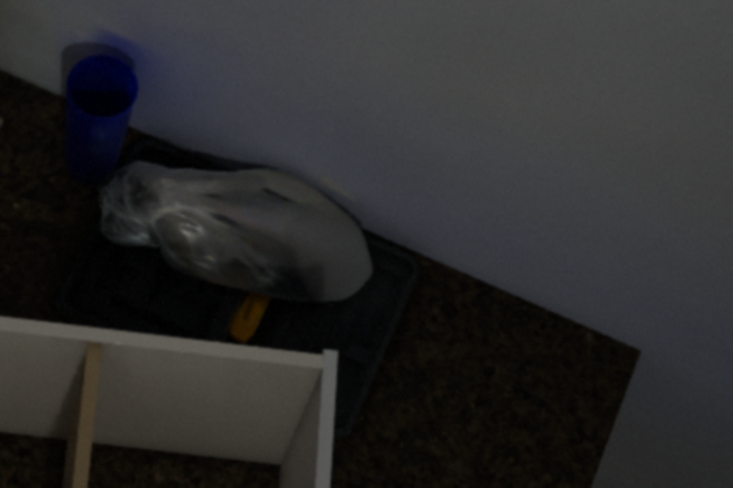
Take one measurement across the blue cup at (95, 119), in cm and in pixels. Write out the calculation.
True span ≈ 6.0 cm
Endpoints: (65, 119), (129, 119)
Apparent span = 129 - 65 = 64 px
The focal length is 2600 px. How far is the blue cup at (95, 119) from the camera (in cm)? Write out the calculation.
Depth = focal length · true span / apparent span = 2600 · 6.0 / 64 = 243.8 cm
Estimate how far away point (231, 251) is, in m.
2.355
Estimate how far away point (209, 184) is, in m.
2.363
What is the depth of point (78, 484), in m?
2.048
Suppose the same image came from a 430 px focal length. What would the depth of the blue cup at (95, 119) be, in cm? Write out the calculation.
Depth = focal length · true span / apparent span = 430 · 6.0 / 64 = 40.3 cm
